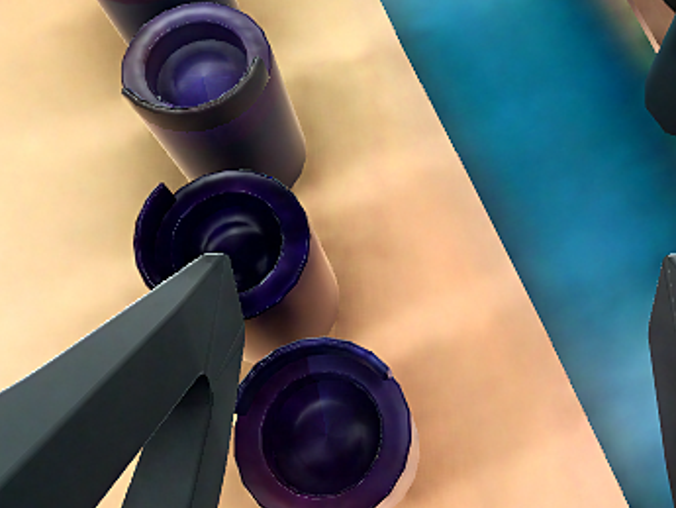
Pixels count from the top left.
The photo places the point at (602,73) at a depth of 0.200 m.
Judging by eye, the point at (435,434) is 0.173 m from the camera.
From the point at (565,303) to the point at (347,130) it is 0.071 m.
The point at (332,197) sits 0.195 m from the camera.
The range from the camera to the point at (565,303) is 0.182 m.
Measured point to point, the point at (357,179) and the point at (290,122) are 0.026 m apart.
